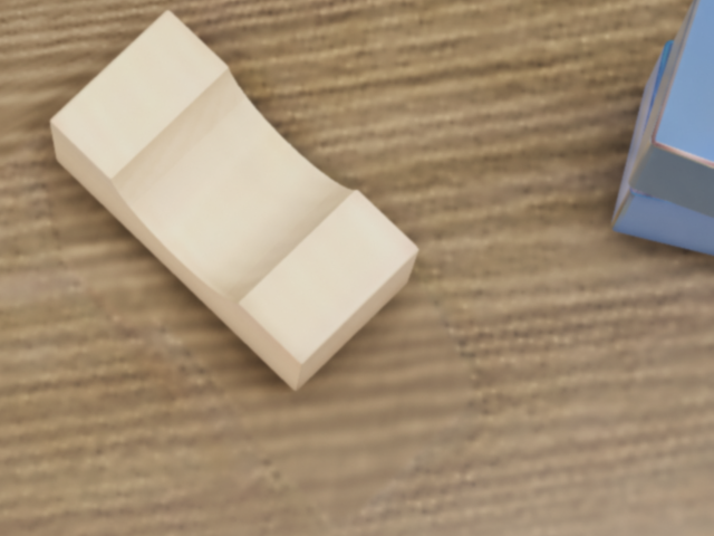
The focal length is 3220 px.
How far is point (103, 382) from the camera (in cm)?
57.3
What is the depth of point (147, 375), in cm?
57.4
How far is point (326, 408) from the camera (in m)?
0.573
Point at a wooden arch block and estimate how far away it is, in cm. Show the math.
Location: (230, 189)
Opposite edges: (100, 71), (363, 325)
Apparent size = √((363 − 100)² + (325 − 71)²) = 366 px
Physical size ≈ 6.3 cm
Depth = focal length × physical size / apparent size = 3220 × 6.3 / 366 = 55.4 cm
